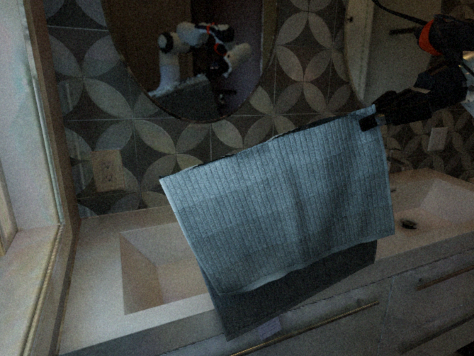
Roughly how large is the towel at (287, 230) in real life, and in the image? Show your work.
Real size ≈ 37.4 cm
Opposite edges: (197, 263), (391, 194)
Size in pixels = √((391 - 197)² + (263 - 194)²) = 206 px
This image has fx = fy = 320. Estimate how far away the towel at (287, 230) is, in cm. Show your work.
Depth = focal length · real size / size in pixels = 320 · 37.4 / 206 = 58.1 cm
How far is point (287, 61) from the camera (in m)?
1.065
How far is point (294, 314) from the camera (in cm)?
72.8
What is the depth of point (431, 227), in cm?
124.9
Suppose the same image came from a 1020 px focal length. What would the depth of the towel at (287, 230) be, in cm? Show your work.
Depth = focal length · real size / size in pixels = 1020 · 37.4 / 206 = 185.2 cm
